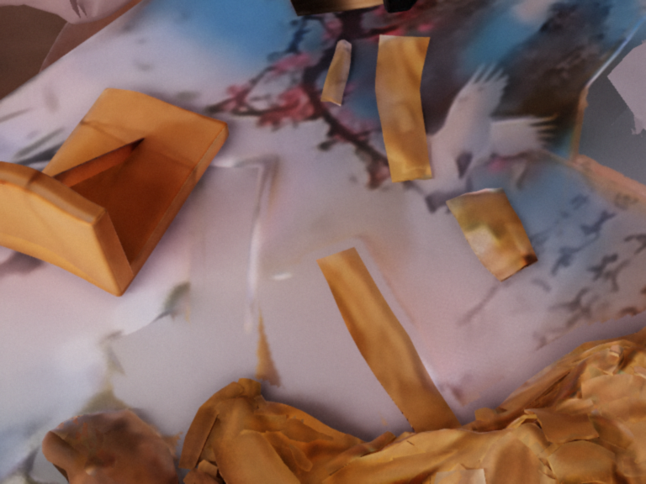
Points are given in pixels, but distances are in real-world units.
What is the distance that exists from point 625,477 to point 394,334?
12.1cm

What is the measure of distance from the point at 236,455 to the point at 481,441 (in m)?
0.100

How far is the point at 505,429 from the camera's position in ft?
1.387

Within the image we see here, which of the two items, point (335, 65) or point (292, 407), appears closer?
point (292, 407)

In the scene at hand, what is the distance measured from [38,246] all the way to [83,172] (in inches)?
1.64

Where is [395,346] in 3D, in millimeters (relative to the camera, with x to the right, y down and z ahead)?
(33, 47, 488)

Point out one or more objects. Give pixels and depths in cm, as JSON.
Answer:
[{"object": "orange-brown l-shaped block", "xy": [104, 162], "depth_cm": 52.1}, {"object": "golden-tan strip", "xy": [406, 65], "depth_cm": 59.0}]

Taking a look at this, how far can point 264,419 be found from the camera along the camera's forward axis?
456mm

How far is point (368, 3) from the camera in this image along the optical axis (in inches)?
24.29

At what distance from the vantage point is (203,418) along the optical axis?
1.493ft

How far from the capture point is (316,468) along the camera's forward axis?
1.449 ft

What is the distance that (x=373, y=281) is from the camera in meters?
0.509

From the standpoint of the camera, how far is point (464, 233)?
1.711 ft

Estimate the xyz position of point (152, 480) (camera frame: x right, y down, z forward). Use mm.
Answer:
(-70, 98, 443)

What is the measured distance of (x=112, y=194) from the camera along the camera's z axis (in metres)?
0.523

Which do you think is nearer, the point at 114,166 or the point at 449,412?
the point at 449,412

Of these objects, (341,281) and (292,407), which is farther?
(341,281)

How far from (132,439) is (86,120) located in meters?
0.184
